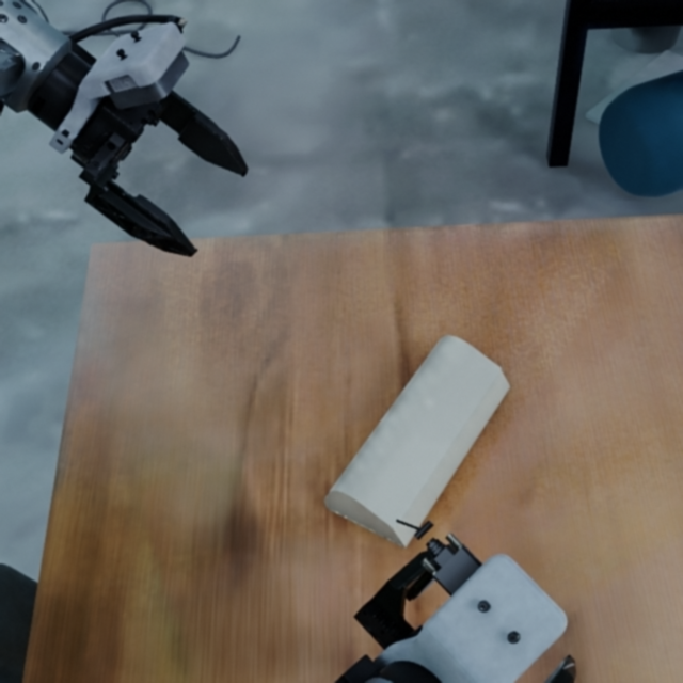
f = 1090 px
**Question:** How far into the scene is point <619, 110>, counting from the camera, in cm?
**Answer:** Its depth is about 199.7 centimeters.

**Question:** Which is further off, point <364, 617> or point <481, 386>?
**Answer:** Point <481, 386> is the more distant one.

**Question:** Could you estimate how far the pale grey oblong block at <399, 460> is from the camera, in cm?
**Answer:** Looks like 77.8 centimeters.

**Question:** Please compute the straight-line distance between point <657, 95> and the pale grey oblong block at <399, 460>. Measure in cm.
**Answer:** They're about 140.3 centimeters apart.

**Question:** Is distance camera to point <657, 95> smaller than 300 centimeters?
**Answer:** Yes.

**Question:** Estimate the real-world distance between point <481, 386> and point <618, 113>. Measure in cm.
**Answer:** The distance is about 132.0 centimeters.

**Question:** What's the as-the-crow-flies distance from point <8, 2> to point <416, 383>, in cm?
**Answer:** I get 38.6 centimeters.

